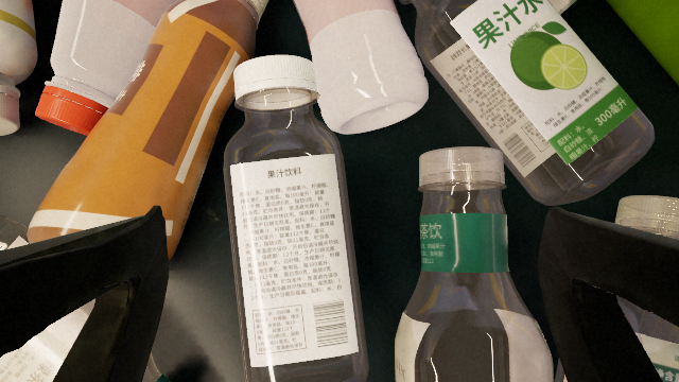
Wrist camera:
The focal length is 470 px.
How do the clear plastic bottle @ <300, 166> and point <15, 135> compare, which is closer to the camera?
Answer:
clear plastic bottle @ <300, 166>
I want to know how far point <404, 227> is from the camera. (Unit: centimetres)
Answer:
25.6
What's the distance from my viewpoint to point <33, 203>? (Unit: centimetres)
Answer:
24.8
